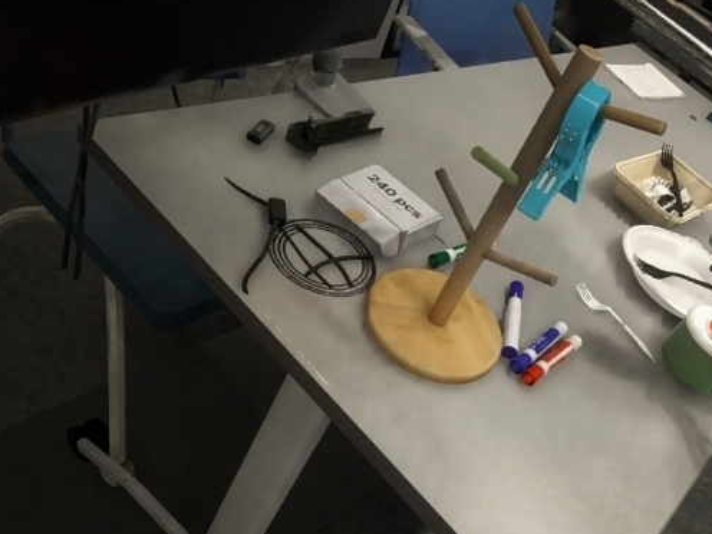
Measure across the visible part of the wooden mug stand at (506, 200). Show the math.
Real size ≈ 35.7 cm
Edges: (417, 375), (586, 45)
Size in the image = √((586 − 417)² + (375 − 45)²) = 371 px
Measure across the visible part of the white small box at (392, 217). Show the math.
Real size ≈ 12.6 cm
Edges: (343, 176), (421, 242)
Size in the image = √((421 − 343)² + (242 − 176)²) = 102 px
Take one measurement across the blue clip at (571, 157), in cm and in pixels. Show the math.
Real size ≈ 11.8 cm
Edges: (540, 218), (607, 90)
Size in the image = √((607 − 540)² + (218 − 90)²) = 144 px
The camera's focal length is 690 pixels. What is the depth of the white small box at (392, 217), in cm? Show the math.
Depth = focal length × real size ÷ size in the image = 690 × 12.6 ÷ 102 = 85.2 cm
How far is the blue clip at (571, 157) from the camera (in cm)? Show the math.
Depth = focal length × real size ÷ size in the image = 690 × 11.8 ÷ 144 = 56.5 cm
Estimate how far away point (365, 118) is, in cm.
100.2
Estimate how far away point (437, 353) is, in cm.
74.3
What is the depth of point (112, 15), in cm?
51.2
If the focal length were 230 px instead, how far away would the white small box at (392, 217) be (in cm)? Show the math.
Depth = focal length × real size ÷ size in the image = 230 × 12.6 ÷ 102 = 28.4 cm
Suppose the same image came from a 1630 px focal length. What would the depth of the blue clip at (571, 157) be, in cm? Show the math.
Depth = focal length × real size ÷ size in the image = 1630 × 11.8 ÷ 144 = 133.6 cm
